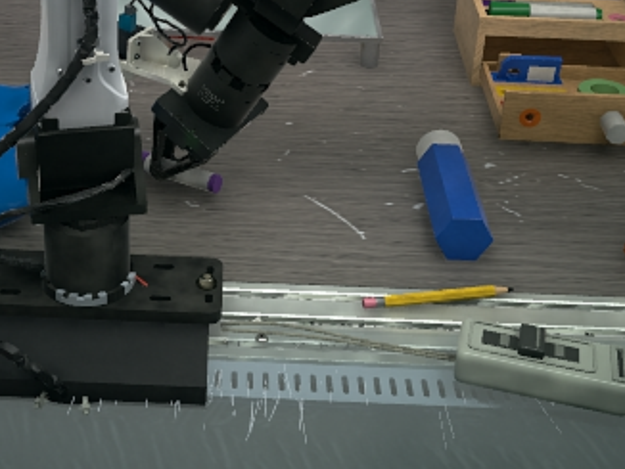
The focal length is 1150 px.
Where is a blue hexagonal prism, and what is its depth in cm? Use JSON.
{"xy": [438, 165], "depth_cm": 98.4}
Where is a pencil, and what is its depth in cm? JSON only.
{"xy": [407, 297], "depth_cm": 87.3}
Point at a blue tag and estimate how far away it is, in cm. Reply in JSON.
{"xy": [530, 71], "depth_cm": 116.1}
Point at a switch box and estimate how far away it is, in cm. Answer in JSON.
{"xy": [560, 360], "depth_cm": 77.1}
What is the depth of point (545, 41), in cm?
129.5
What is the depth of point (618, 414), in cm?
75.6
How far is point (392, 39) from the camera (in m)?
1.313
